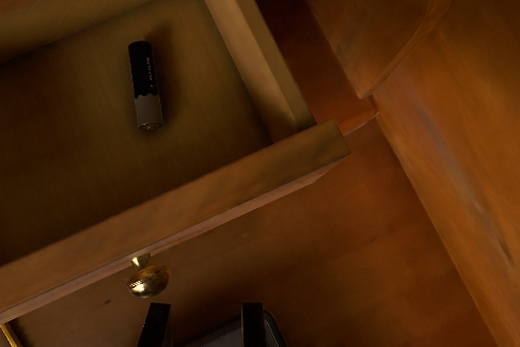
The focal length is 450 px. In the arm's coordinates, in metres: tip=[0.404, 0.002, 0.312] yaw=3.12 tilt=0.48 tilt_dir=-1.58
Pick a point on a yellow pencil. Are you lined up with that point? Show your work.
Yellow pencil: at (9, 330)
Where the gripper would land: (223, 276)
Error right in the image ≈ -0.185 m
Error up in the image ≈ -0.045 m
Image right, in the arm's axes = (cos(yaw), sin(yaw)) = (cos(3.12), sin(3.12)) = (-1.000, 0.022)
Image up, in the arm's axes = (-sin(yaw), cos(yaw)) = (-0.022, -1.000)
Move = error right · image right + error up · image up = -0.185 · (-1.000, 0.022) + (-0.045) · (-0.022, -1.000) = (0.186, 0.041) m
New position = tip + move = (0.404, 0.002) + (0.186, 0.041) = (0.590, 0.043) m
Distance to move = √(0.186² + 0.041²) = 0.190 m
Lined up (within 0.02 m)? 0.190 ≥ 0.02, so no
